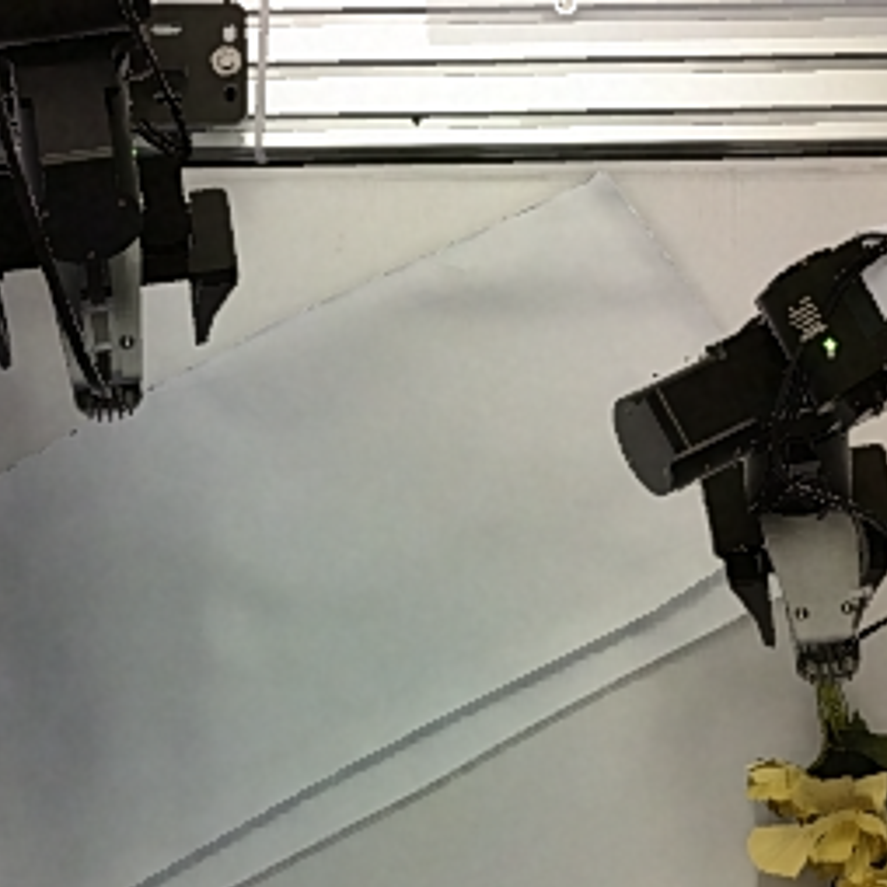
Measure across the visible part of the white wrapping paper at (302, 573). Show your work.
Physical span ≈ 26.8 cm
Endpoints: (192, 366), (418, 789)
Span in the image = √((418 − 192)² + (789 − 366)²) = 480 px
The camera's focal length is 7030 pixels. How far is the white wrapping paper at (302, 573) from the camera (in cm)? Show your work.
Depth = focal length × physical span ÷ span in the image = 7030 × 26.8 ÷ 480 = 392.5 cm
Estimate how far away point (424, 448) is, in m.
3.913
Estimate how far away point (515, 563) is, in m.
3.904
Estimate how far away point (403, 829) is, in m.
3.886
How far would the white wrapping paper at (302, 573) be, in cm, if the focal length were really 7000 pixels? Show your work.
Depth = focal length × physical span ÷ span in the image = 7000 × 26.8 ÷ 480 = 390.8 cm
